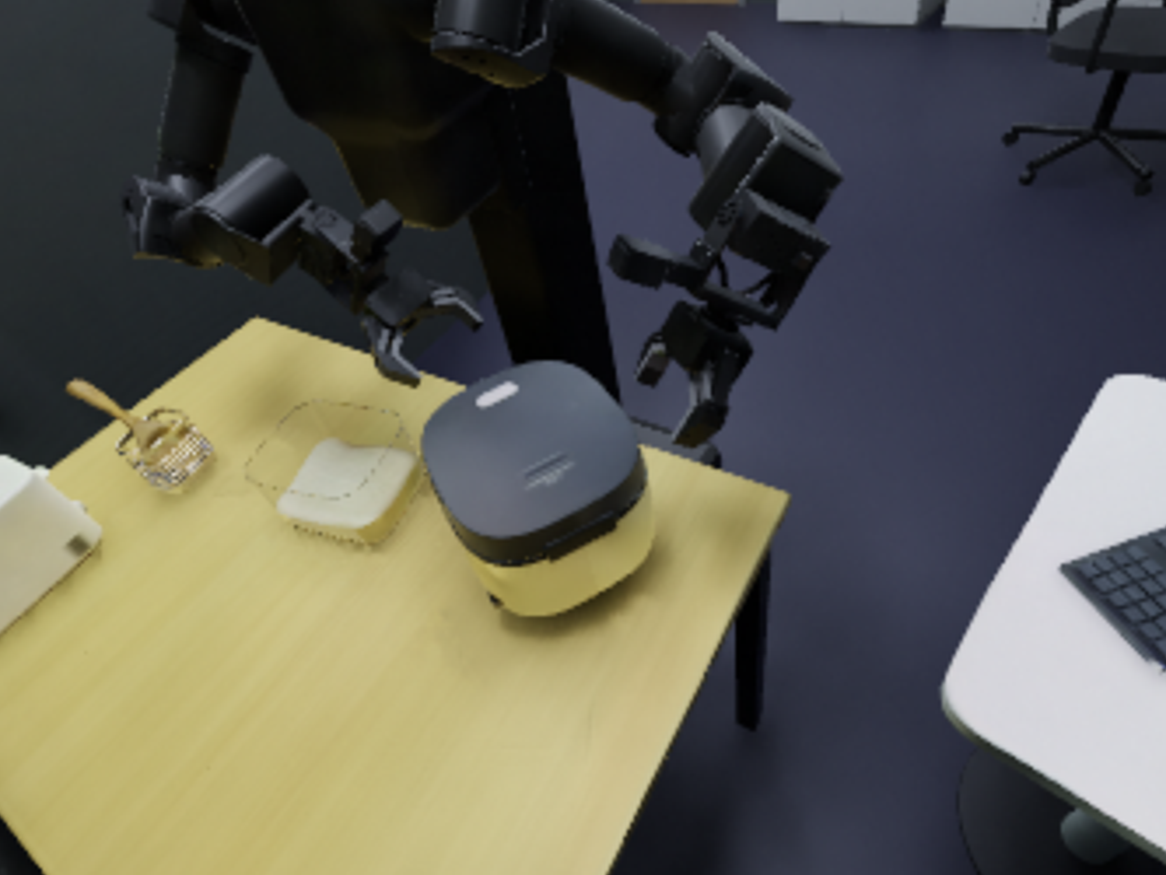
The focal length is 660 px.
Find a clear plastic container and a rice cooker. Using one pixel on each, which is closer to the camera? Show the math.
Clear plastic container: at (369, 498), depth ≈ 88.2 cm
Rice cooker: at (540, 481), depth ≈ 70.4 cm
Compare the depths: 70.4 < 88.2
Answer: rice cooker
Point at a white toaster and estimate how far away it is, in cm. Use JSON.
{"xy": [26, 533], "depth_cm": 92.5}
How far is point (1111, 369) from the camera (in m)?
1.880
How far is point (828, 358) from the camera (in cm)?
210.7
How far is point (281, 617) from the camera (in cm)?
87.9
